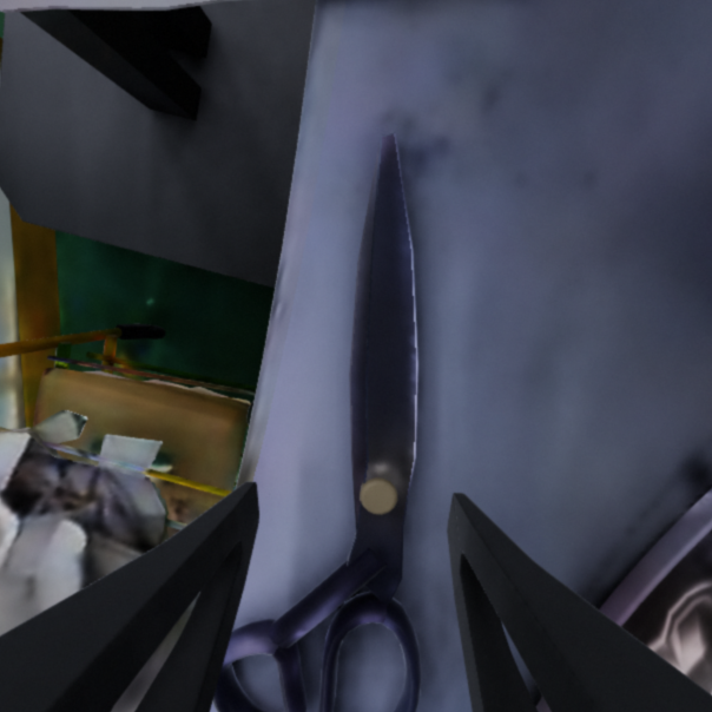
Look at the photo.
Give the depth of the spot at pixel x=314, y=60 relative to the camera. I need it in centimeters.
11.7cm
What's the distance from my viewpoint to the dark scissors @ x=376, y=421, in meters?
0.125m
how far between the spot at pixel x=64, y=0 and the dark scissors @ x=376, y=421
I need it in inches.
6.2in
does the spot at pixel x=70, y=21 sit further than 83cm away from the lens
no
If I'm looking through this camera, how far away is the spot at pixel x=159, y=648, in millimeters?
407mm
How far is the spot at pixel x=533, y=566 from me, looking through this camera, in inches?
2.8in
